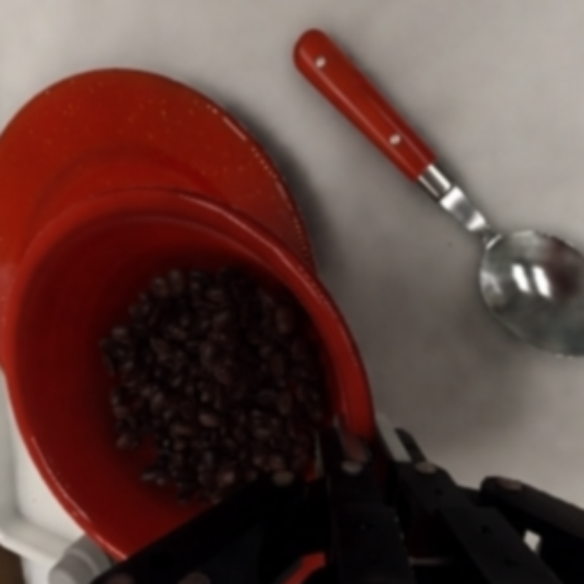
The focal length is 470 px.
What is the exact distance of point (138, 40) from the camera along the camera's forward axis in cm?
28.6

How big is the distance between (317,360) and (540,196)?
0.407 ft

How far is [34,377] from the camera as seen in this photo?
19.7 centimetres

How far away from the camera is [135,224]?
6.73 inches

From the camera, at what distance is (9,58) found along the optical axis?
31.7 centimetres

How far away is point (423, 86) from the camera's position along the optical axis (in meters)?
0.24

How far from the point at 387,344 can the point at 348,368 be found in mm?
124

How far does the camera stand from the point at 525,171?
23.1 centimetres

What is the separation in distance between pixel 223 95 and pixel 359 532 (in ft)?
0.80

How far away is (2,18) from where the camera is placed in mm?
315

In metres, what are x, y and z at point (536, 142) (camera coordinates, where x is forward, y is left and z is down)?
(0.229, -0.103, -0.059)

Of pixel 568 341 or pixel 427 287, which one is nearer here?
pixel 568 341

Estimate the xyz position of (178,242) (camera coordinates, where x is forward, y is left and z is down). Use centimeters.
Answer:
(19.3, 4.7, -1.7)

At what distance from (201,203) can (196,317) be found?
0.07 m

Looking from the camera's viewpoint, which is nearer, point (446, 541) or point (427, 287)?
point (446, 541)

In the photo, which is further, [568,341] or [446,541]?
[568,341]

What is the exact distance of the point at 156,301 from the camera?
20.0 cm
